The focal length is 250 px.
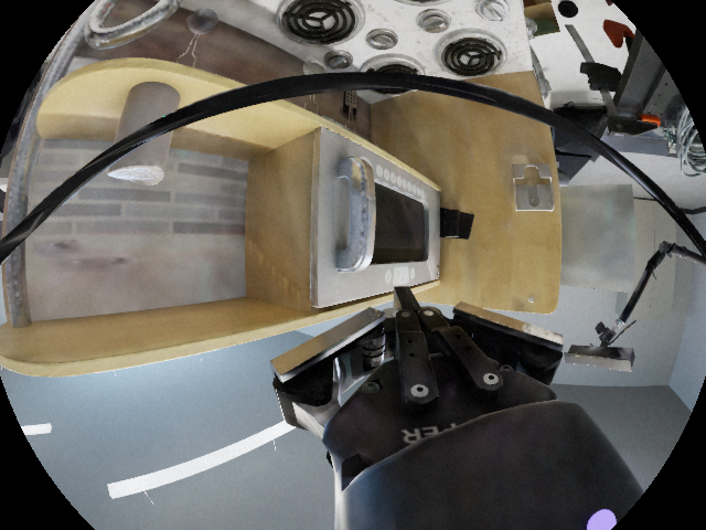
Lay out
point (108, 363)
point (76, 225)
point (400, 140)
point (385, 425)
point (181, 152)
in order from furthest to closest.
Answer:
point (400, 140)
point (181, 152)
point (76, 225)
point (108, 363)
point (385, 425)

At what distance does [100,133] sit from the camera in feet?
0.420

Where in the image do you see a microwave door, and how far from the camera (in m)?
(378, 203), 0.301 m

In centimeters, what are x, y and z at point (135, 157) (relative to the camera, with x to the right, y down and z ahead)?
(-12.7, -6.3, 10.0)

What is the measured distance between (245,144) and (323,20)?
245 mm

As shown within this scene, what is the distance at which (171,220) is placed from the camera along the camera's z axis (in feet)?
0.721

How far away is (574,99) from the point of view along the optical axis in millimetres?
853

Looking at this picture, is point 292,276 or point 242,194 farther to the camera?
point 242,194

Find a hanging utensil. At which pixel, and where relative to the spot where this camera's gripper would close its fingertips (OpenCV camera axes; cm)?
[196, 22], offset (-21.8, -31.0, -0.8)

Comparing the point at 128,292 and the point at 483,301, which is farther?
the point at 483,301

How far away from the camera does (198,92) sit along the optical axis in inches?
4.94

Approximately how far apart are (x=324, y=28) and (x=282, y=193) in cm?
29.9

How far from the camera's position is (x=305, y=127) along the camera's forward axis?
0.206 m

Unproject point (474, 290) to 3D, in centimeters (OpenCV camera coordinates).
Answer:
(22.0, 4.7, 42.2)

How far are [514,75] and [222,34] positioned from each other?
1.707ft

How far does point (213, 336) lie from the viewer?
0.469ft

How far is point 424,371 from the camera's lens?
0.076 meters

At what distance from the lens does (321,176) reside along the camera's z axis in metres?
0.210

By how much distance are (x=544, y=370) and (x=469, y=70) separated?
505 millimetres
